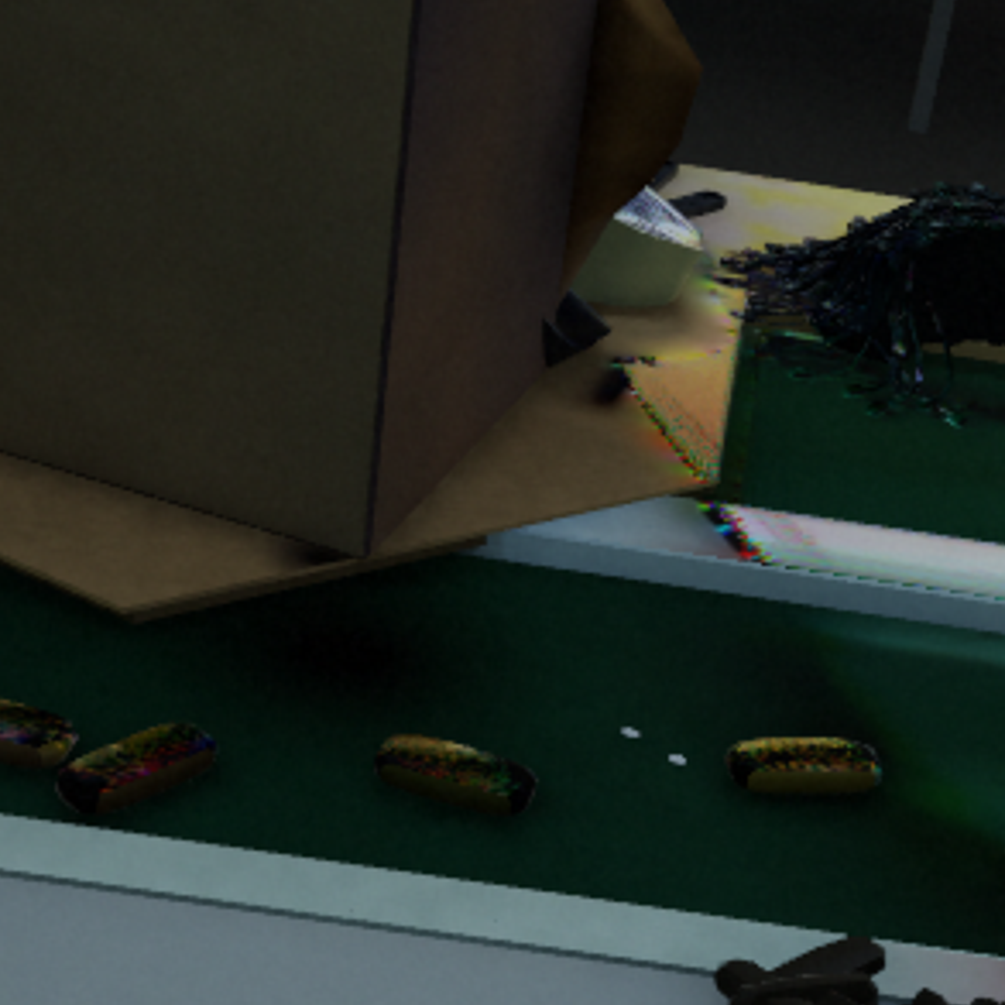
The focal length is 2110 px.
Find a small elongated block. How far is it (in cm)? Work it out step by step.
Location: (190, 756)
Endpoints: (64, 798), (209, 737)
Size in the image = √((209 - 64)² + (798 - 737)²) = 157 px
Physical size ≈ 9.1 cm
Distance from the camera = focal length × physical size / size in the image = 2110 × 9.1 / 157 = 122.3 cm
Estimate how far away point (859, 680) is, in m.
1.390
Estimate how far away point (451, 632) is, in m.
1.371
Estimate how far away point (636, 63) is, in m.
1.511
